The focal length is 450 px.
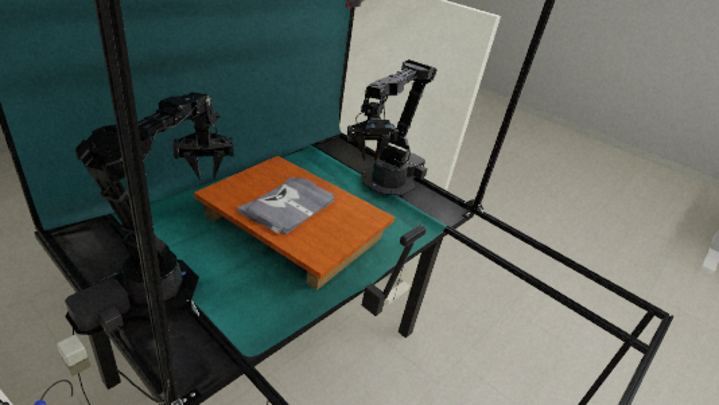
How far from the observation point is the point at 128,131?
0.555 m

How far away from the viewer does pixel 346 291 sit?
1.260 m

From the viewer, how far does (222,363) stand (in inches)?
39.88

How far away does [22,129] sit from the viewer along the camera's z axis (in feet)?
3.646

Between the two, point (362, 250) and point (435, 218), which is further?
point (435, 218)

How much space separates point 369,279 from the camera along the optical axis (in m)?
1.315

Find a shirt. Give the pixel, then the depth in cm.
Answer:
(294, 198), 141.3 cm

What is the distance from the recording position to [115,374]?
1.647 meters

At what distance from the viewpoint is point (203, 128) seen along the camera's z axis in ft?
3.775

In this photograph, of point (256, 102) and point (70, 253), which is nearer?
point (70, 253)

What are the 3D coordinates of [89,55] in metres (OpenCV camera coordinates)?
(-0.692, -0.376, 1.152)

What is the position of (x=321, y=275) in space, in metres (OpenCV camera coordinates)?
(-0.101, 0.190, 1.177)

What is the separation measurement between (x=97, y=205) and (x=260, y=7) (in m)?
0.798

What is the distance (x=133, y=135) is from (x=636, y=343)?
51.88 inches

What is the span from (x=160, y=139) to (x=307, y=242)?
23.10 inches

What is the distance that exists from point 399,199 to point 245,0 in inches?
32.65

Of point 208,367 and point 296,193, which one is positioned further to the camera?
point 296,193

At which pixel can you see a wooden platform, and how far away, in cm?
[354, 230], 134.9 cm

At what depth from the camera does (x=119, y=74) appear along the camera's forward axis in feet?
1.693
